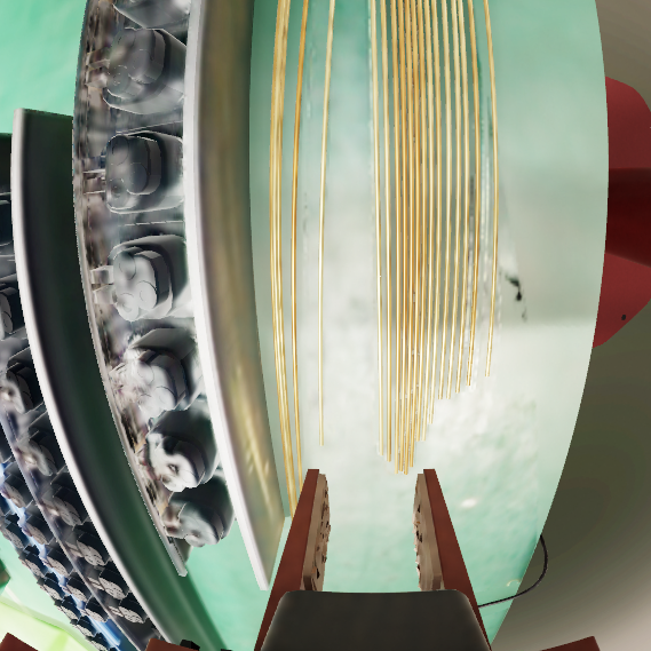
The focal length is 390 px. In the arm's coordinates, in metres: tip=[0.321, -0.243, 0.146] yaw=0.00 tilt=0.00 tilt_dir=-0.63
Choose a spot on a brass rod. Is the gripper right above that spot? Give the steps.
Brass rod: at (324, 142)
Going straight down, the gripper lands at: (370, 369)
Offset right in the picture ≈ -0.021 m
Offset up in the picture ≈ 0.115 m
Picture right, in the arm's axes = (cos(yaw), sin(yaw)) = (cos(0.00), sin(0.00)) = (1.000, 0.000)
Picture up, in the arm's axes = (-sin(yaw), cos(yaw)) = (0.000, 1.000)
Move = offset right · picture right + offset up · picture up = -0.021 · (1.000, 0.000) + 0.115 · (0.000, 1.000) = (-0.021, 0.115) m
Goal = tip + move = (0.321, -0.243) + (-0.021, 0.115) = (0.300, -0.128) m
Length of the move = √((-0.021)² + 0.115²) = 0.117 m
Lined up (within 0.02 m)? 0.117 ≥ 0.02, so no
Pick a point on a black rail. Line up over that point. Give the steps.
Black rail: at (166, 256)
Going straight down, the gripper lands at: (370, 369)
Offset right in the picture ≈ -0.075 m
Offset up in the picture ≈ 0.071 m
Picture right, in the arm's axes = (cos(yaw), sin(yaw)) = (cos(0.00), sin(0.00)) = (1.000, 0.000)
Picture up, in the arm's axes = (-sin(yaw), cos(yaw)) = (0.000, 1.000)
Move = offset right · picture right + offset up · picture up = -0.075 · (1.000, 0.000) + 0.071 · (0.000, 1.000) = (-0.075, 0.071) m
Goal = tip + move = (0.321, -0.243) + (-0.075, 0.071) = (0.246, -0.172) m
Length of the move = √((-0.075)² + 0.071²) = 0.103 m
Lined up to begin with (within 0.02 m)? 0.103 ≥ 0.02, so no
